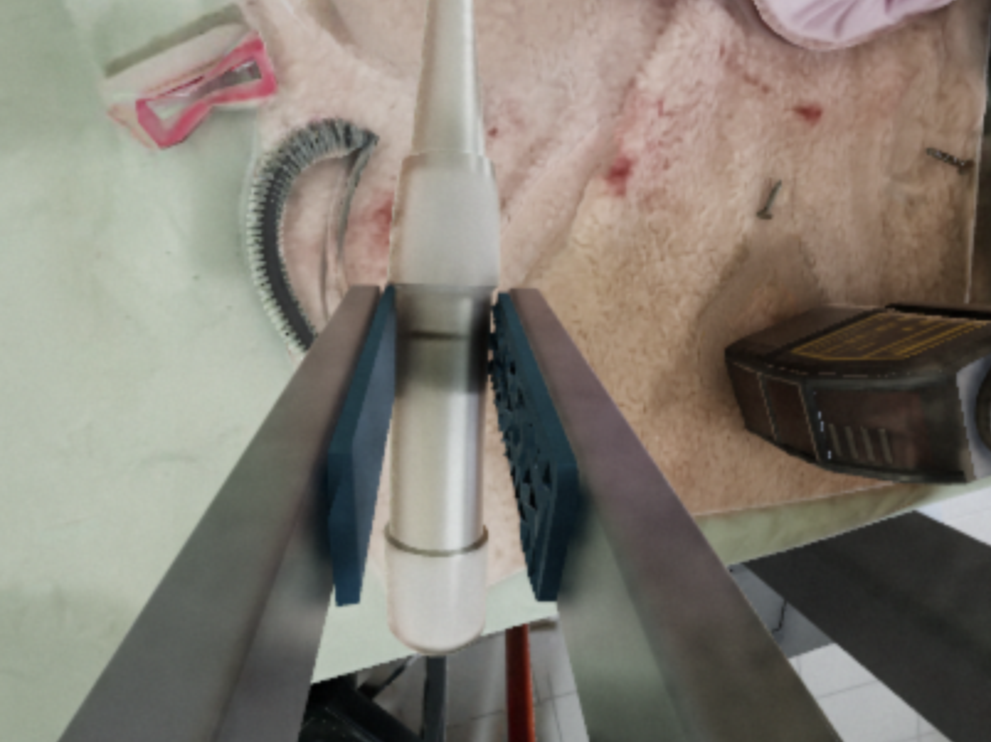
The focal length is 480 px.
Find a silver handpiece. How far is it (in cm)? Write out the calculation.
Location: (442, 311)
Endpoints: (397, 302), (492, 304)
Size in pixels = √((492 - 397)² + (304 - 302)²) = 95 px
True size ≈ 1.8 cm
Distance = focal length · true size / size in pixels = 480 · 1.8 / 95 = 9.1 cm
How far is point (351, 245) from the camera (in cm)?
24.9
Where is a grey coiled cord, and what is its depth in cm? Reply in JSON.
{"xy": [282, 163], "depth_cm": 22.5}
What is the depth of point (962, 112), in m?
0.26
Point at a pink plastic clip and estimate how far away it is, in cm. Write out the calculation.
Location: (240, 57)
Endpoints: (148, 135), (271, 61)
Size in pixels = √((271 - 148)² + (135 - 61)²) = 144 px
True size ≈ 7.0 cm
Distance = focal length · true size / size in pixels = 480 · 7.0 / 144 = 23.3 cm
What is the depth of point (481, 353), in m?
0.09
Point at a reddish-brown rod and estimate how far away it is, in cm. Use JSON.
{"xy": [516, 703], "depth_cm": 79.8}
